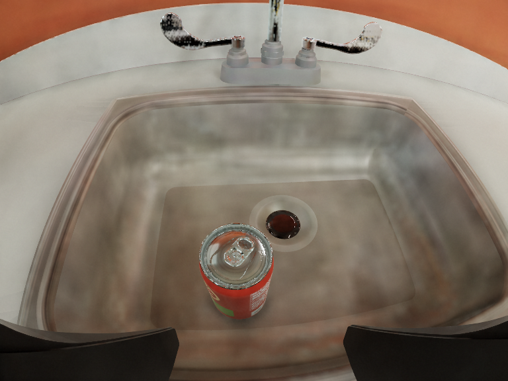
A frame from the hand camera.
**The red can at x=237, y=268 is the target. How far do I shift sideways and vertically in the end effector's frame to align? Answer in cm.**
left: 1.5; down: 1.7

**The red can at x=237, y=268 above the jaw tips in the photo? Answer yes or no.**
yes

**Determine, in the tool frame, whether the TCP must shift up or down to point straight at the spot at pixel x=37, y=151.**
up

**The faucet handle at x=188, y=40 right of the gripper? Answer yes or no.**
no

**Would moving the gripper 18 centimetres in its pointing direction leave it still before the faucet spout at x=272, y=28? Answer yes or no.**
yes

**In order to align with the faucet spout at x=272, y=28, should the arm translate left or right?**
right

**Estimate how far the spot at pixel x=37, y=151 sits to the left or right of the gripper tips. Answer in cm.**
left: 28.9

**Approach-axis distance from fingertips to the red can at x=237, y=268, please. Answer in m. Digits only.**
0.078

